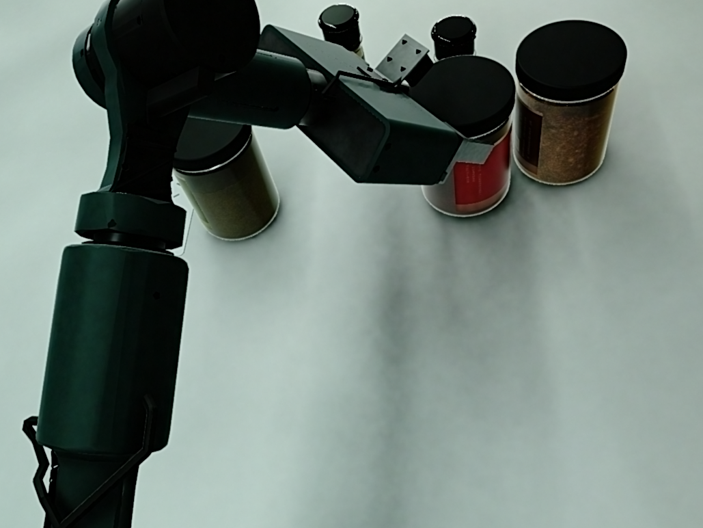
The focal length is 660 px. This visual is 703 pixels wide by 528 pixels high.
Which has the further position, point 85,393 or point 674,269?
point 674,269

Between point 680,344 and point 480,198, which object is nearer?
point 680,344

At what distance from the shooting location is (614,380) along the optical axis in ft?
1.662

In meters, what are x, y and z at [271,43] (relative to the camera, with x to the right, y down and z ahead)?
(-0.058, -0.161, 0.477)

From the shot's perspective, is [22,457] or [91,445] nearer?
[91,445]

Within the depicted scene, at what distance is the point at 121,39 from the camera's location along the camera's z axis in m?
0.299

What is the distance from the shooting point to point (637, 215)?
586 millimetres

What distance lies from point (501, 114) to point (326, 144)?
0.522 ft

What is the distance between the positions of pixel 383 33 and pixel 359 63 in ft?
1.039

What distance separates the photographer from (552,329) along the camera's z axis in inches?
21.20

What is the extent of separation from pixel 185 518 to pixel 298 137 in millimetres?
401

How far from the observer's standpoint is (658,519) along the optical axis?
44.9 cm

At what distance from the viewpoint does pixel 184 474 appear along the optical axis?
1.705 ft

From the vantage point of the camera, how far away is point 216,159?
0.550 metres

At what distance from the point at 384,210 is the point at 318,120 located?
0.677 feet

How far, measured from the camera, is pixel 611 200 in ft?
1.966

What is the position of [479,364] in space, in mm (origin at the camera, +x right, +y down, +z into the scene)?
(102, 81, 531)
